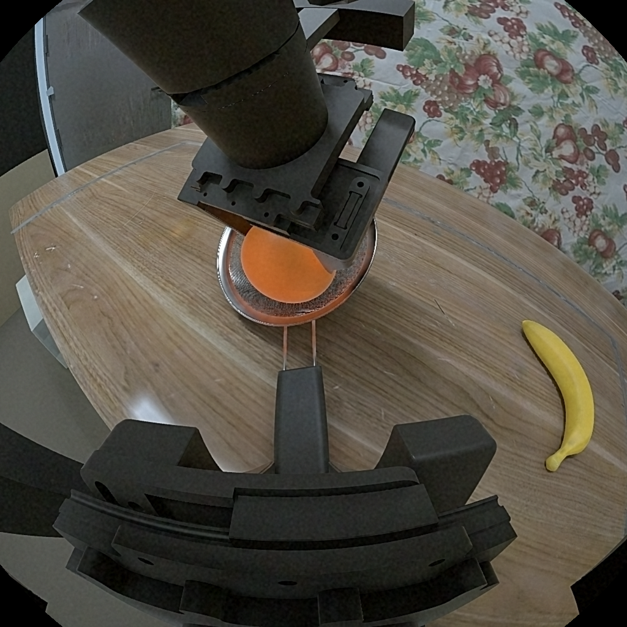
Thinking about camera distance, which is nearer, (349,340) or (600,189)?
(349,340)

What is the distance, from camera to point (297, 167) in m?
0.112

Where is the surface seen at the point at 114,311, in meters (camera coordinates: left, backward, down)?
(0.190, -0.216, -0.001)

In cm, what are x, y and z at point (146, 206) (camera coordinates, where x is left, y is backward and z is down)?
(24.9, -33.8, -15.9)

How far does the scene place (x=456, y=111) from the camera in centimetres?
43.8

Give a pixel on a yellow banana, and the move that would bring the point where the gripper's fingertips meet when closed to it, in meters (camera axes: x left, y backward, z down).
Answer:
(581, 409), offset (-0.277, -0.029, 0.007)

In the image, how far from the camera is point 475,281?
1.033 ft

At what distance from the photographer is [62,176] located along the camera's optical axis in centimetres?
43.3

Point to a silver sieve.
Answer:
[291, 431]

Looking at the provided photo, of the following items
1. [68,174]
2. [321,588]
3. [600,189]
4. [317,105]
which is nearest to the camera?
[321,588]

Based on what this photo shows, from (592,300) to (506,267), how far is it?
0.276m

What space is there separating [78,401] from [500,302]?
1.482 metres

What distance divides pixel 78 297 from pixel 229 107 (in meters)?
0.271

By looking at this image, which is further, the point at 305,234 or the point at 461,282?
the point at 461,282

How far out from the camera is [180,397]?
179 millimetres

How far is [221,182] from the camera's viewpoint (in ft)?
0.395

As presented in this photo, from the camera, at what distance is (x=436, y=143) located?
1.698ft

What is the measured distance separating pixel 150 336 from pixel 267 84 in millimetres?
209

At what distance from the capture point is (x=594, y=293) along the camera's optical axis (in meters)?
0.385
